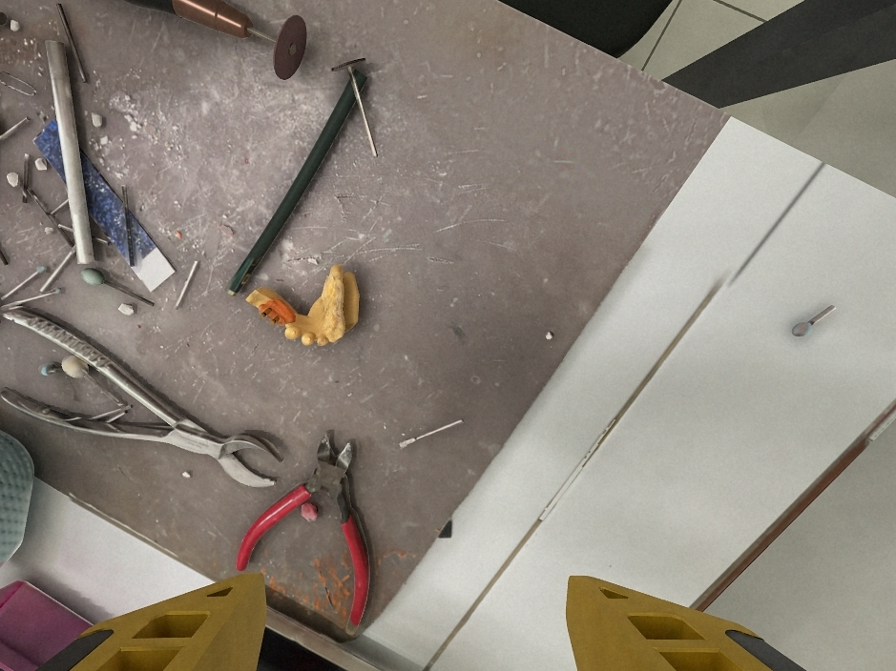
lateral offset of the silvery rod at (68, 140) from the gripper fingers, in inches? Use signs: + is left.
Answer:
+7.2
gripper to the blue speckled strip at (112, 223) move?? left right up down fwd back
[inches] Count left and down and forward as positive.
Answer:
(+6.7, -3.4, +6.8)
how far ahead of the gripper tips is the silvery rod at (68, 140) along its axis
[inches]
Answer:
6.4
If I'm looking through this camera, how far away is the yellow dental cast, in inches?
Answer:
9.7
